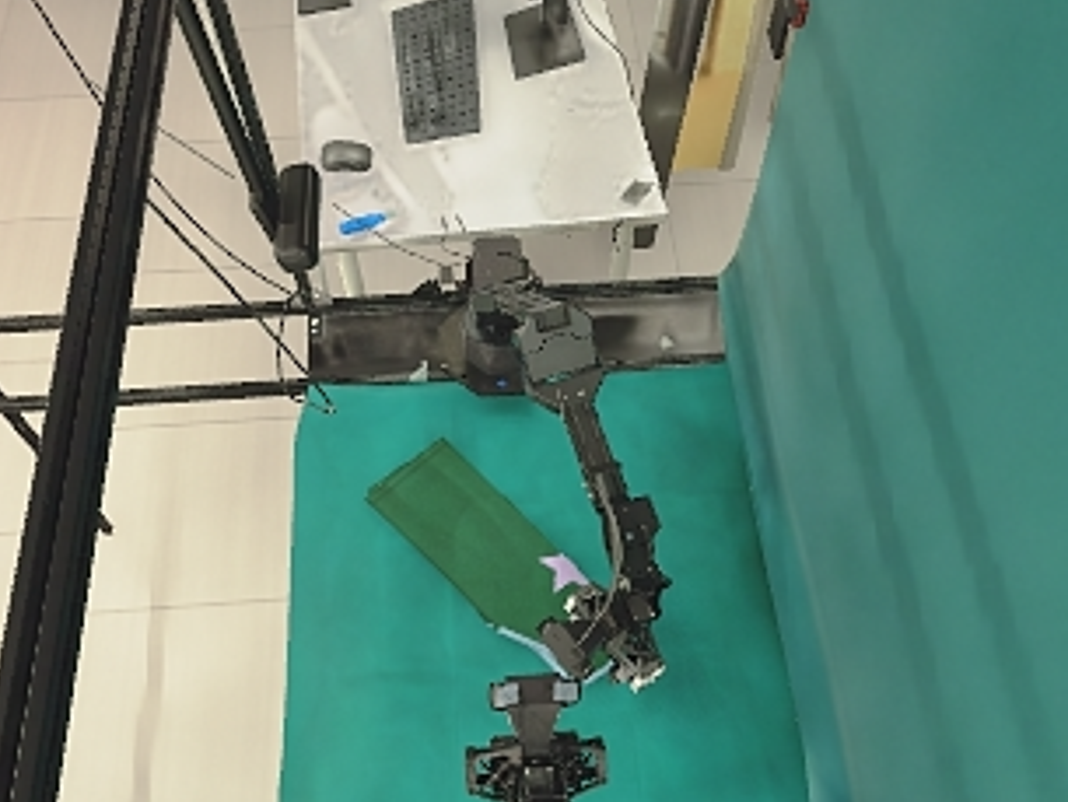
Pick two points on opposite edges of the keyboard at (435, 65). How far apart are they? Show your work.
True size: about 16.2 cm
Endpoints: (396, 70), (476, 61)
Apparent size = sqrt((476 - 396)^2 + (70 - 61)^2) = 81 px
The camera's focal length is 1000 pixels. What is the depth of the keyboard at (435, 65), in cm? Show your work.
Distance = focal length * true size / apparent size = 1000 * 16.2 / 81 = 200.0 cm
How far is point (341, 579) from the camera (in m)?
1.484
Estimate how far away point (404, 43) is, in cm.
203.8
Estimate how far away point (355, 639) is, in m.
1.441
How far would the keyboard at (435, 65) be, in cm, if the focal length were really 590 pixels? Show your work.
Distance = focal length * true size / apparent size = 590 * 16.2 / 81 = 118.0 cm
